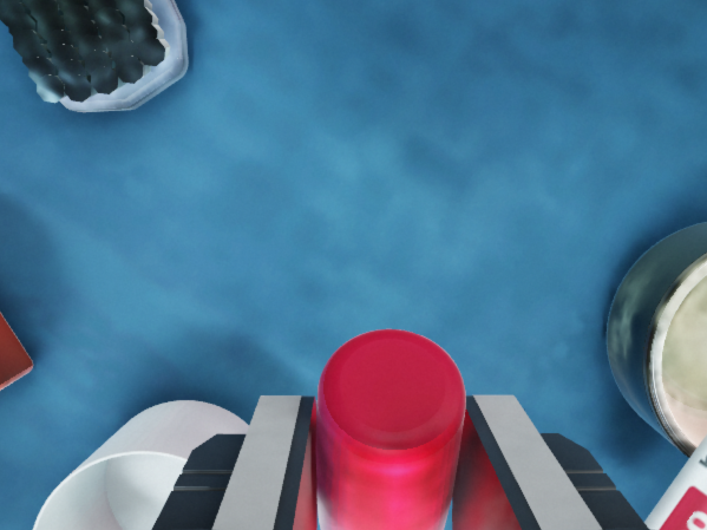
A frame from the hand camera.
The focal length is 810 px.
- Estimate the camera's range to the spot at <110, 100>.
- The spot at <110, 100> sits about 20.4 cm away.
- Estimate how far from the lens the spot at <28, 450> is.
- I'd estimate 22.7 cm.
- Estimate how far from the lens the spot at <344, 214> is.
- The spot at <344, 214> sits about 21.7 cm away.
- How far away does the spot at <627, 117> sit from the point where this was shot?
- It's about 21.3 cm away.
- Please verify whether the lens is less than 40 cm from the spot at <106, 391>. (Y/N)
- Y
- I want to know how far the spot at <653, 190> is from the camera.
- About 21.6 cm.
